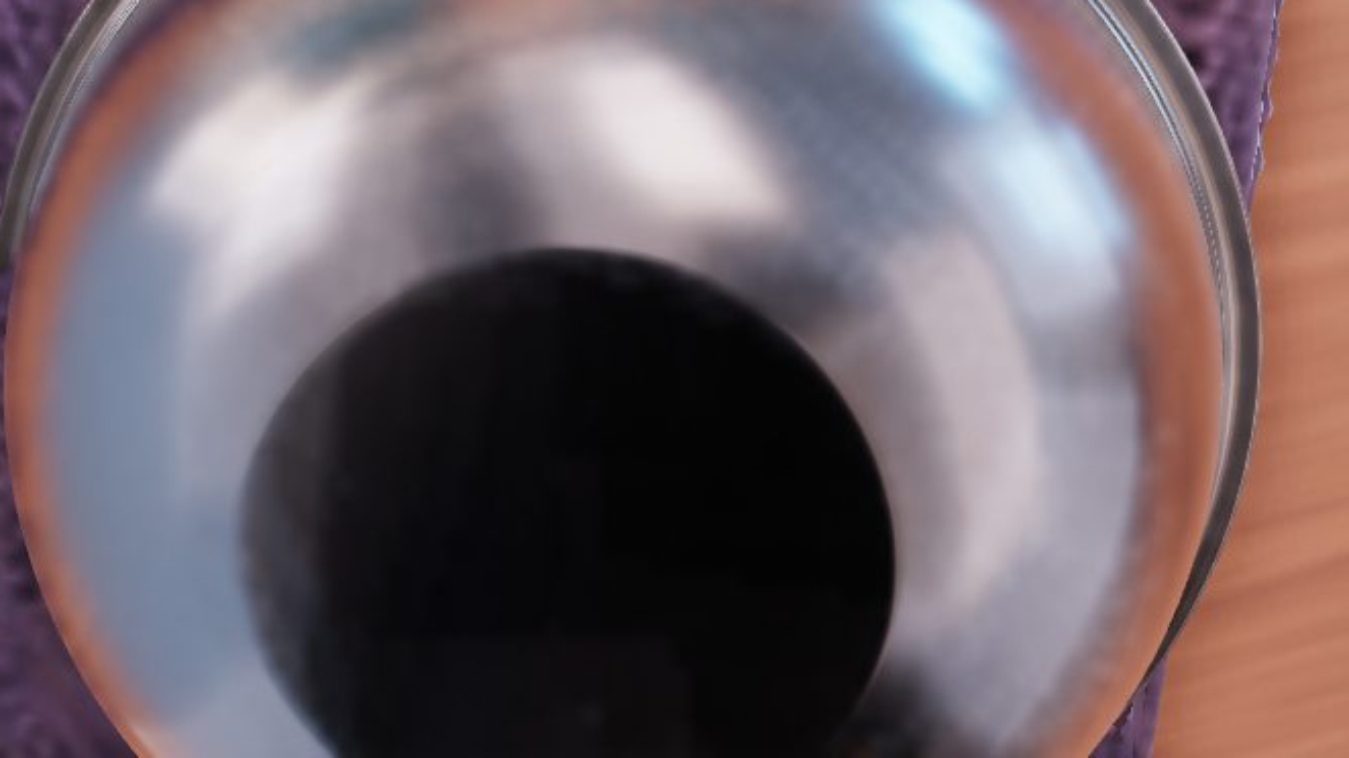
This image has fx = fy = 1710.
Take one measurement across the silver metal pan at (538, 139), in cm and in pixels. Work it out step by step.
Physical size ≈ 8.8 cm
Edges: (8, 171), (1236, 171)
Apparent size = 1236 - 8 = 1228 px
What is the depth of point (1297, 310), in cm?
14.2
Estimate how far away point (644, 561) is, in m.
0.103
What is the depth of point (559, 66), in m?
0.101
